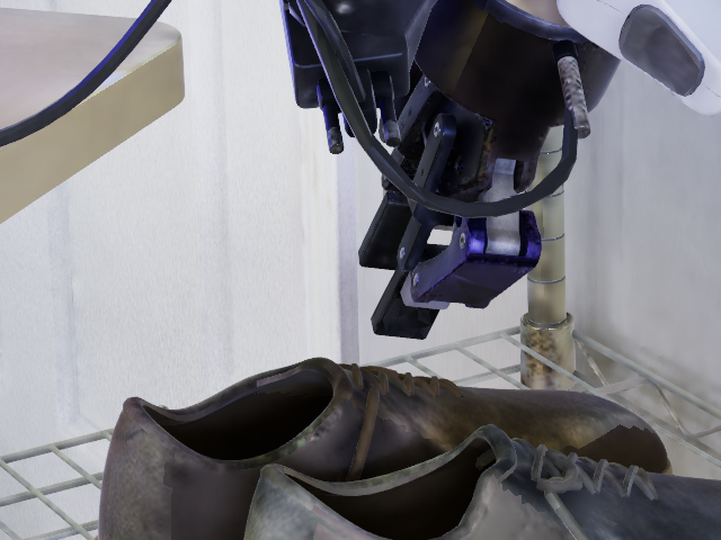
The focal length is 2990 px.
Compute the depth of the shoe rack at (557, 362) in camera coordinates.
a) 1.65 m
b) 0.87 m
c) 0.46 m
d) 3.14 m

a

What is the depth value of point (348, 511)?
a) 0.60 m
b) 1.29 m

b

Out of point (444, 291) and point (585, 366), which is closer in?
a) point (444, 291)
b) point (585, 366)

a

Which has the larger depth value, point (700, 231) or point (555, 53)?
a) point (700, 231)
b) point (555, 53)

a

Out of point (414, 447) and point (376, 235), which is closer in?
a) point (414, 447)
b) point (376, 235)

b

